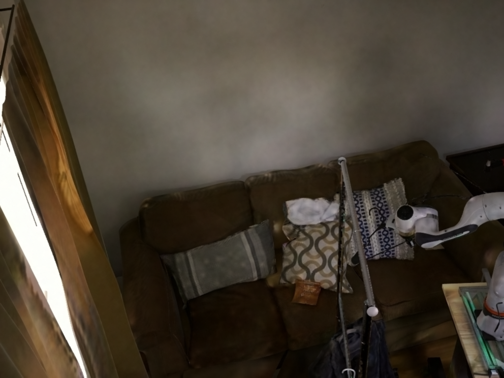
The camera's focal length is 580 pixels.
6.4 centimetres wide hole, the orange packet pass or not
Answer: nope
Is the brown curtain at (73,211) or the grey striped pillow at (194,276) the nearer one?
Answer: the brown curtain
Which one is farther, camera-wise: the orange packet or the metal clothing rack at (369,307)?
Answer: the orange packet
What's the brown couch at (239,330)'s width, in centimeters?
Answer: approx. 51 centimetres
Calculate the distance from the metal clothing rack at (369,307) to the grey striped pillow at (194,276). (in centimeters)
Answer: approx. 177 centimetres
